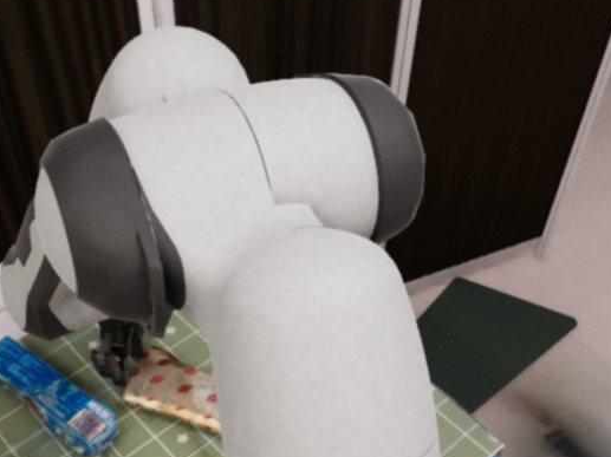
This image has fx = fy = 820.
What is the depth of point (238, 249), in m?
0.398
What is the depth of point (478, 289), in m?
2.180
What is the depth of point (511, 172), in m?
1.965
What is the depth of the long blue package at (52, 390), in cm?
103.4
